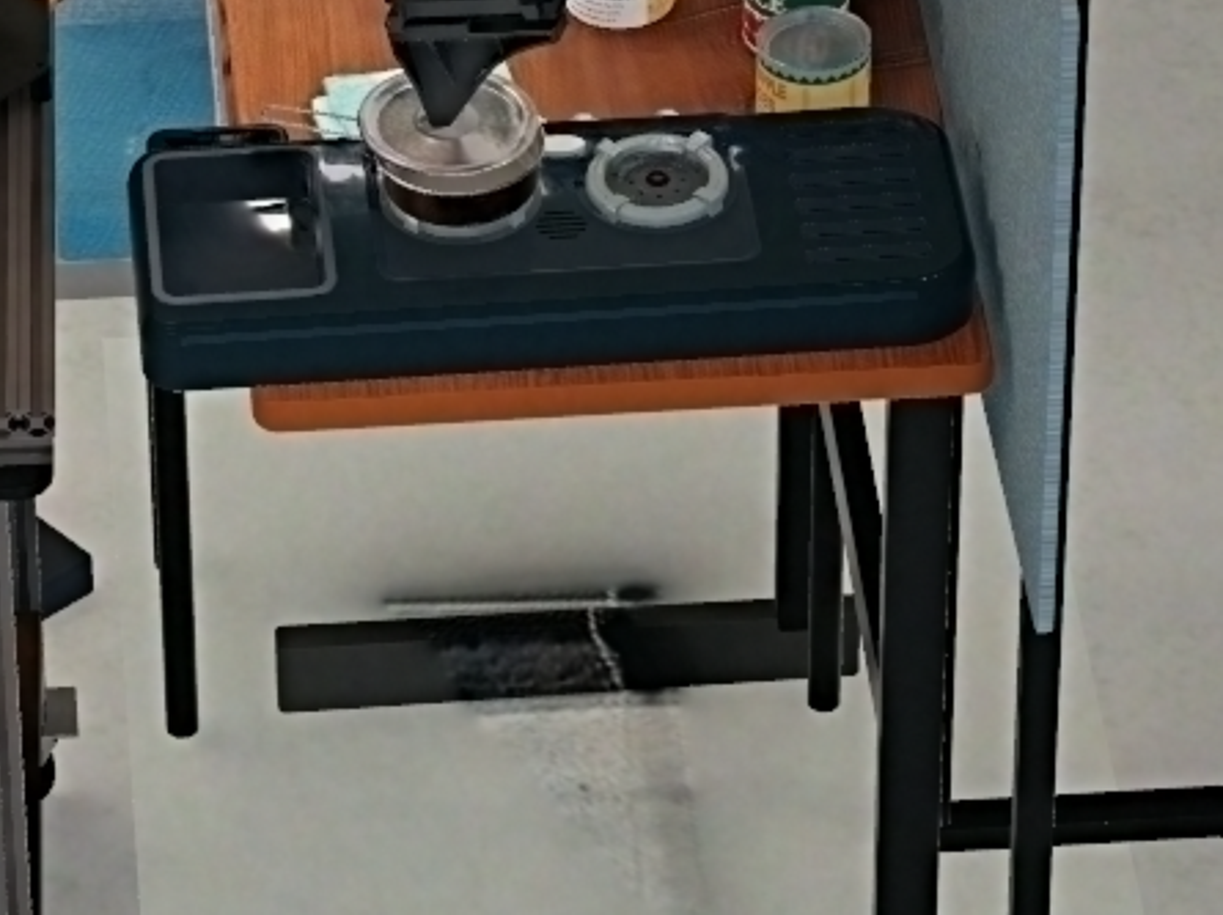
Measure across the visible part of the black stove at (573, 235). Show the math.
True size: about 47.1 cm
Edge pixels: (131, 263), (967, 211)
Apparent size = sqrt((967 - 131)^2 + (263 - 211)^2) = 838 px
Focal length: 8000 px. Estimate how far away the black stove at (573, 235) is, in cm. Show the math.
Depth = focal length * true size / apparent size = 8000 * 47.1 / 838 = 449.6 cm
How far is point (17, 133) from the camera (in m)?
4.670
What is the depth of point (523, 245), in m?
4.498
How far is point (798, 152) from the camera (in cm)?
455.2
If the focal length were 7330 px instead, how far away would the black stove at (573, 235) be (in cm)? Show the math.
Depth = focal length * true size / apparent size = 7330 * 47.1 / 838 = 412.0 cm
